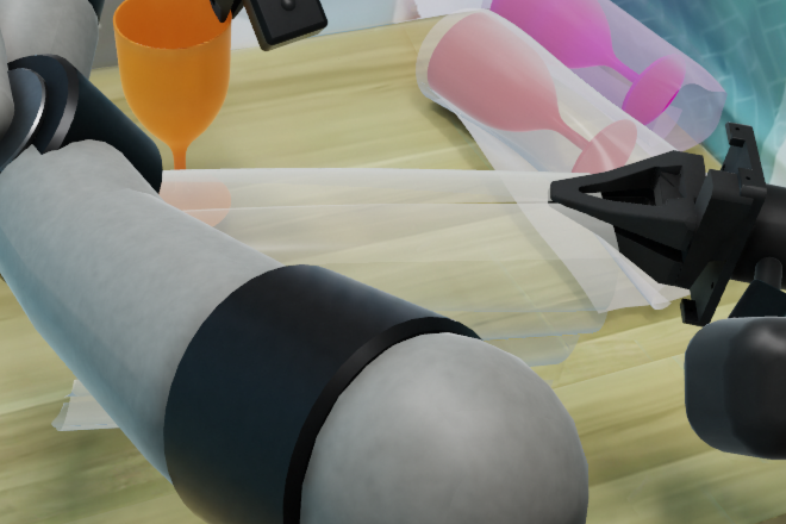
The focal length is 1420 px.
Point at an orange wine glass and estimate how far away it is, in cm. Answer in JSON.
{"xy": [181, 81], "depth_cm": 96.9}
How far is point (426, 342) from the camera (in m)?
0.39
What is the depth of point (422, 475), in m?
0.36
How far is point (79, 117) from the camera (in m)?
0.56
